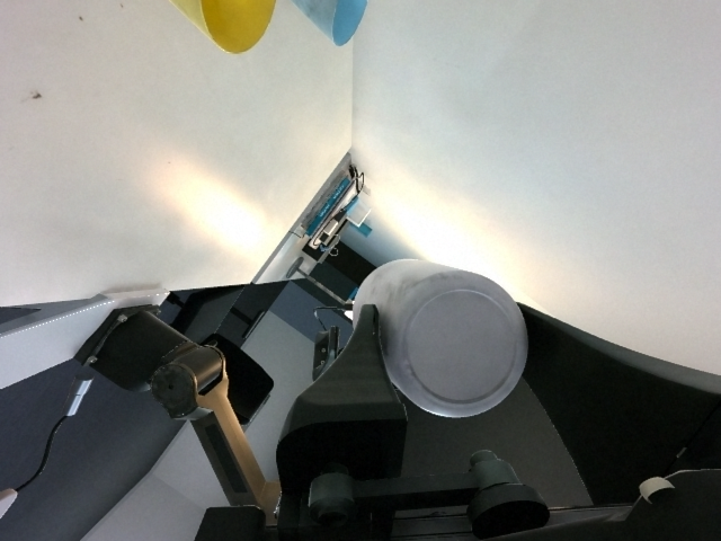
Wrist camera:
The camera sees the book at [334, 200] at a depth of 1.045 m.
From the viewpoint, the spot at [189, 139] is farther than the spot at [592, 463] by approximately 0.257 m.
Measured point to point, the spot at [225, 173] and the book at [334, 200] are 0.625 m apart.
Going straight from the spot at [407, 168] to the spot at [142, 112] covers 0.697 m.
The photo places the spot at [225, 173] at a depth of 0.442 m.
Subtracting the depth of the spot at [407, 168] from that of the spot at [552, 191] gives -0.306 m.
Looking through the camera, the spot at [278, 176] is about 0.615 m away.
